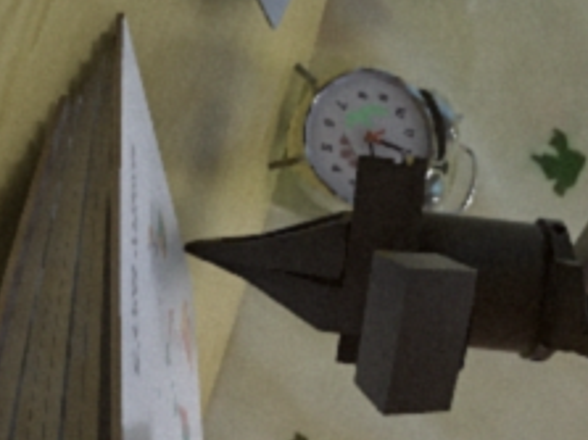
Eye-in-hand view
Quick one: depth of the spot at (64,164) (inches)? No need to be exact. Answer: 5 inches
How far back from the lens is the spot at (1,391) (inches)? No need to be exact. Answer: 4 inches
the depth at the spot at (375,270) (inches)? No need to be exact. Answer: 7 inches
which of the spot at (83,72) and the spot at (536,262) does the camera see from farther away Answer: the spot at (536,262)
